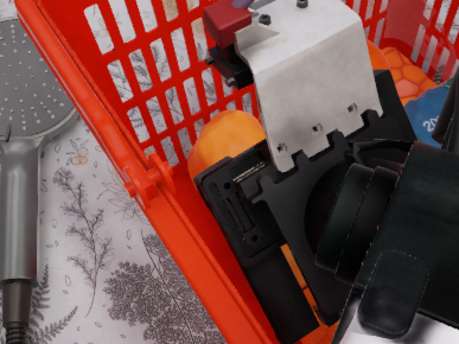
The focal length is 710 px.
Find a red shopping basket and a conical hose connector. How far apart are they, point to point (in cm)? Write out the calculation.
Red shopping basket: pixel (49, 24), depth ≈ 37.2 cm
Conical hose connector: pixel (16, 310), depth ≈ 51.8 cm
Offset in the image plane ≈ 18.7 cm
Depth offset = 51.8 - 37.2 = 14.6 cm
Straight-line distance = sqrt(offset in the image plane^2 + depth offset^2) = sqrt(18.7^2 + 14.6^2) = 23.7 cm
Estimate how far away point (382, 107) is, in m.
0.34
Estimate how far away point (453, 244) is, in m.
0.16
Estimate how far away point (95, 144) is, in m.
0.62
